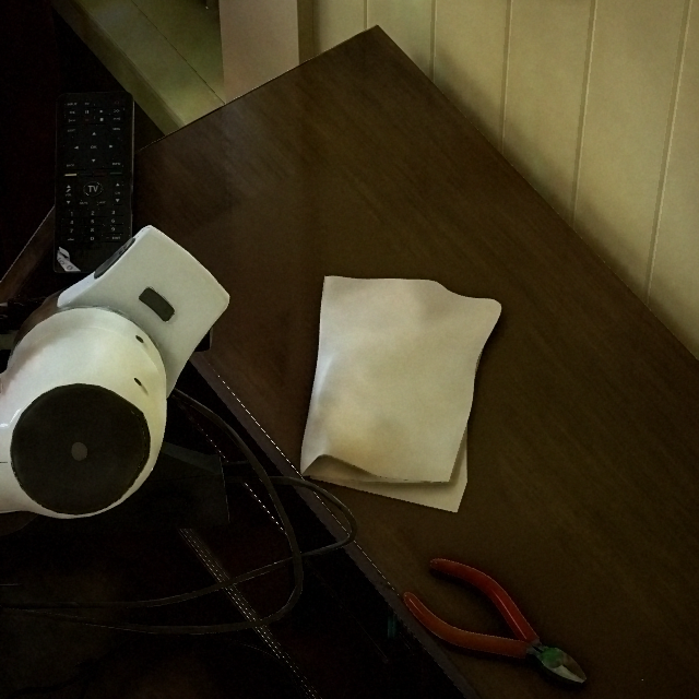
Estimate how far from the lens the folded paper at (368, 354) is.
=> 1.73 m
how far between the folded paper at (368, 354) and the black remote control at (102, 208)
=> 0.21 m
Quick check: how far is the spot at pixel (624, 19) from the spot at pixel (139, 223)?
=> 0.37 m
I need the actual distance from the spot at pixel (529, 387) to the spot at pixel (380, 375), not the on-screen one.
=> 0.10 m
